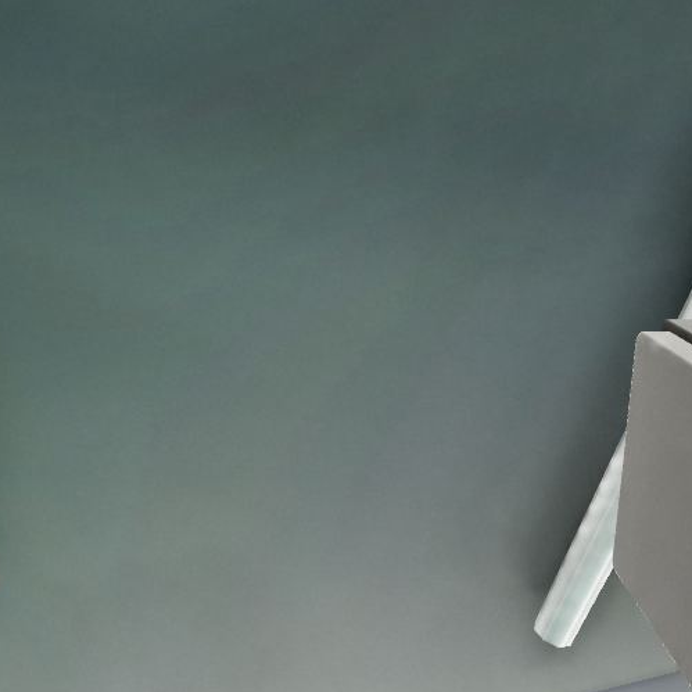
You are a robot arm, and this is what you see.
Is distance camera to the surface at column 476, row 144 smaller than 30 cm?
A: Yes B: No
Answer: A
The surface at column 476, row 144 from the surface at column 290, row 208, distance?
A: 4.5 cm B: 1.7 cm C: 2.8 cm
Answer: C
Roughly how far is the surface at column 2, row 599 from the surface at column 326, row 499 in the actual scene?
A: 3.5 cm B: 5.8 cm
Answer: B
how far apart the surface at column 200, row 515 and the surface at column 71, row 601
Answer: 2.8 cm
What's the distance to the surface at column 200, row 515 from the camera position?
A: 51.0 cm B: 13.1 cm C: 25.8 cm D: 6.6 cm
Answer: B
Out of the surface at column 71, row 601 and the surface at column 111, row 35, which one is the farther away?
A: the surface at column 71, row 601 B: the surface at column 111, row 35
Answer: A
